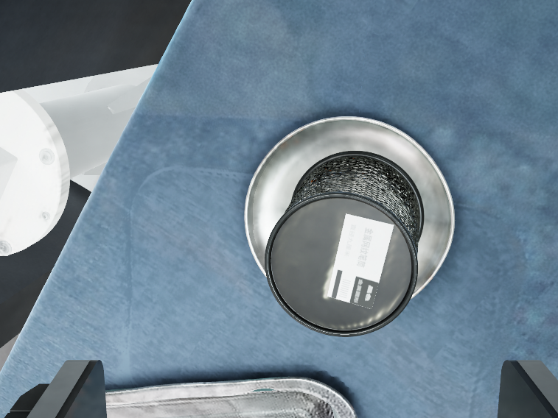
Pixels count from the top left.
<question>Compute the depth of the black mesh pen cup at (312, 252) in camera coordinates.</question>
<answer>356 mm</answer>
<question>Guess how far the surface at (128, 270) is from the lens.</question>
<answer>494 mm</answer>
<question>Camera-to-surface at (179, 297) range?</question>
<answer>492 mm</answer>
